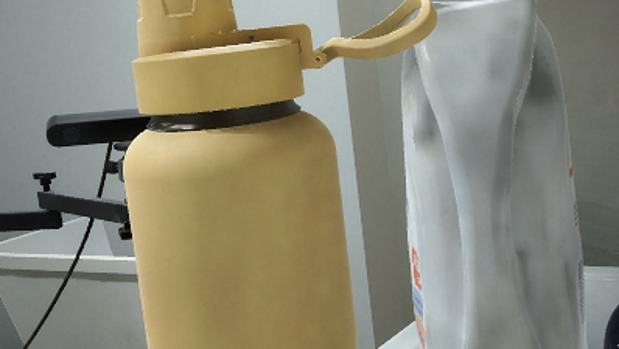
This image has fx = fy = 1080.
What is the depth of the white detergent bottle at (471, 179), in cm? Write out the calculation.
Actual span ≈ 9.7 cm
Edge pixels: (405, 185), (572, 170)
Apparent span = √((572 − 405)² + (185 − 170)²) = 168 px
Depth = focal length × actual span ÷ apparent span = 1080 × 9.7 ÷ 168 = 62.4 cm
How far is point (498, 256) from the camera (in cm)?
59.8
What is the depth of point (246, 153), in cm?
41.5
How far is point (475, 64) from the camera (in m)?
0.60
